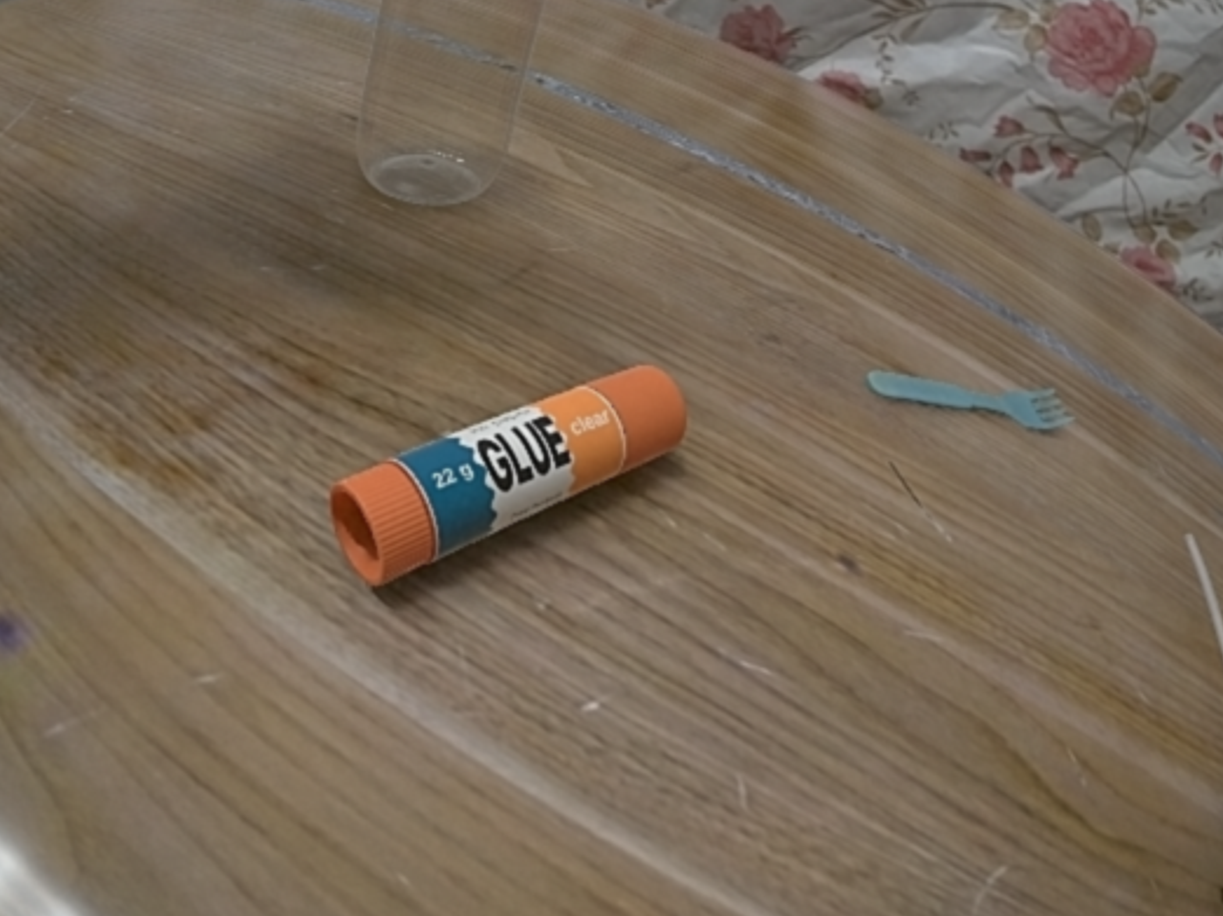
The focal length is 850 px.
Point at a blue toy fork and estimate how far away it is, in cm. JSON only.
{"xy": [1008, 406], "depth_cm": 35.8}
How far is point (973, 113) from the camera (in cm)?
59.5
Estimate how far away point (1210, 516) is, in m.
0.38
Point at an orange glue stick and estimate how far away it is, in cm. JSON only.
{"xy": [446, 488], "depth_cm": 18.7}
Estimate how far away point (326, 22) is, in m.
0.41
